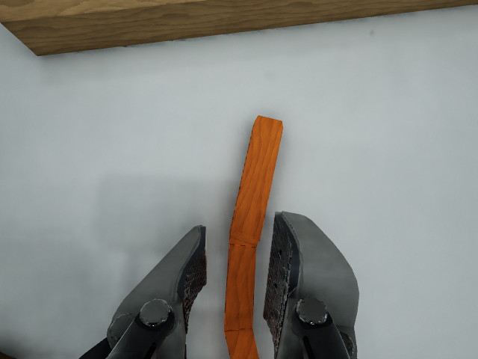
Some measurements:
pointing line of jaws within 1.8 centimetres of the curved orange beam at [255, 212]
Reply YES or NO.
YES

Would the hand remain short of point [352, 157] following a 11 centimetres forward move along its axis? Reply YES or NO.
NO

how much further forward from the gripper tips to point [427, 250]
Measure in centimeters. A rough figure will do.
Projected onto the approach axis, the distance from the fingertips to point [427, 250] comes to 2 centimetres.

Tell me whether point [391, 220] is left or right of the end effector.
Compared with the jaws, point [391, 220] is off to the right.

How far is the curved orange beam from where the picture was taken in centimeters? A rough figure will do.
The z-distance from the camera to the curved orange beam is 14 centimetres.

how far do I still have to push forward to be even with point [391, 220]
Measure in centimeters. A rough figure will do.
To be level with point [391, 220], the gripper must still advance 3 centimetres.

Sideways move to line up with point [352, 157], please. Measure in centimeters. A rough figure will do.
The arm's lateral step to align the jaws with point [352, 157] is 6 centimetres to the right.

